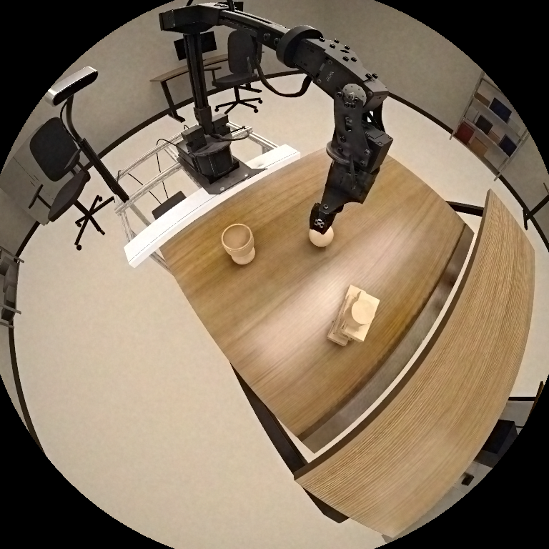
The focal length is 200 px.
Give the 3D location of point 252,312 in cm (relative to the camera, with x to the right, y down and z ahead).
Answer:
(-3.3, 5.9, 30.3)

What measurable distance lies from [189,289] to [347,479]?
0.34 m

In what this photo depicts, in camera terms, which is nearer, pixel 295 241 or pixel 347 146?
pixel 347 146

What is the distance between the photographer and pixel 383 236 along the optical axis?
1.128 feet

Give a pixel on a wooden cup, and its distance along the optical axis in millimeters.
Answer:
[240,251], 285 millimeters

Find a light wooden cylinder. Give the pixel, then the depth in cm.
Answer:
[357, 318], 20.8 cm

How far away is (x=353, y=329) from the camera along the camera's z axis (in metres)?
0.23

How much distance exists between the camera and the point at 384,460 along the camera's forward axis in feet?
0.36

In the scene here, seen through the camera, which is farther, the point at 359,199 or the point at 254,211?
the point at 254,211

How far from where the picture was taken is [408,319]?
284 mm

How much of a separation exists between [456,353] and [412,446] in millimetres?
106

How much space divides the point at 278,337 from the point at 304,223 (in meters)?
0.21

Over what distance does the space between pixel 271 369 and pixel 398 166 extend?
581mm

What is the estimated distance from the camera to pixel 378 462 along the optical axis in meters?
0.11

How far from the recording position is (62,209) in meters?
0.88

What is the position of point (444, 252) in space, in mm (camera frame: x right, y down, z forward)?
(372, -48, 327)

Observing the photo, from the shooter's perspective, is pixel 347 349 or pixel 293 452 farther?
pixel 347 349

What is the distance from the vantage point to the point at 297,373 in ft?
0.88

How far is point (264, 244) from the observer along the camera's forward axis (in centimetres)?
34.6
